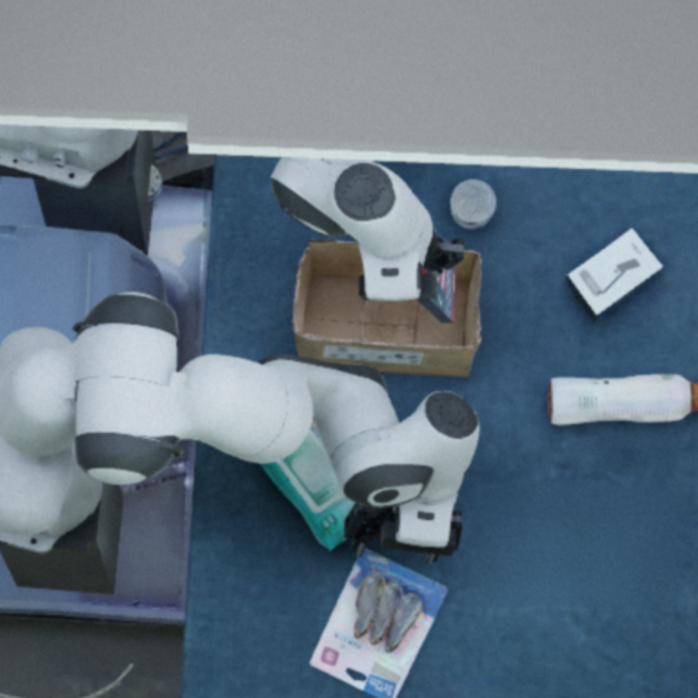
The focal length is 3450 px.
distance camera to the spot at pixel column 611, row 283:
4.59 metres
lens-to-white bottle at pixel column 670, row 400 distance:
4.52 metres
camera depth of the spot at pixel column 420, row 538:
4.23 metres
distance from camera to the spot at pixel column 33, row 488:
4.15 metres
